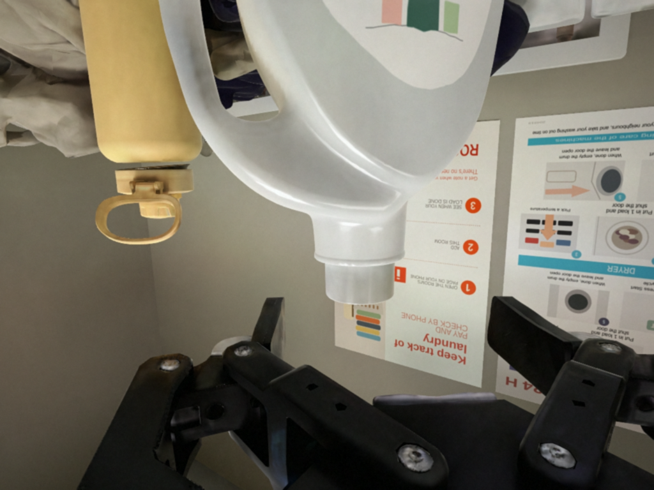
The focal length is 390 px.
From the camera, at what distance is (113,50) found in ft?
1.025

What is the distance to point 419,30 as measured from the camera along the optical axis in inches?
7.38

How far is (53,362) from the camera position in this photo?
1.363m

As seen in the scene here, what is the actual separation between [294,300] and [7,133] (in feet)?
2.844

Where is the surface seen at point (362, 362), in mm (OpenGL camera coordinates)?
(100, -332, -1096)

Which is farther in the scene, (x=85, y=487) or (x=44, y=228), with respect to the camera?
(x=44, y=228)

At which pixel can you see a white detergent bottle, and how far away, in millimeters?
[386, 65], 187 millimeters

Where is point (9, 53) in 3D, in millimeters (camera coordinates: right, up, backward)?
(-322, 194, -394)

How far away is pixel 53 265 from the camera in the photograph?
52.57 inches

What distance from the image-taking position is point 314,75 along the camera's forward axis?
0.183 meters

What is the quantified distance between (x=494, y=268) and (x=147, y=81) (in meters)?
0.758

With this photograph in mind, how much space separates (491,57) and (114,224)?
1.566m

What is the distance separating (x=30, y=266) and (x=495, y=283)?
55.50 inches

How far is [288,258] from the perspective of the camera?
118.8 cm

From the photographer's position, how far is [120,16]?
0.308m

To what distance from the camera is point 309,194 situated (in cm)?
20.2

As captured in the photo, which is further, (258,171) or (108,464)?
(258,171)

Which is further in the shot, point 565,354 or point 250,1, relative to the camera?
point 250,1
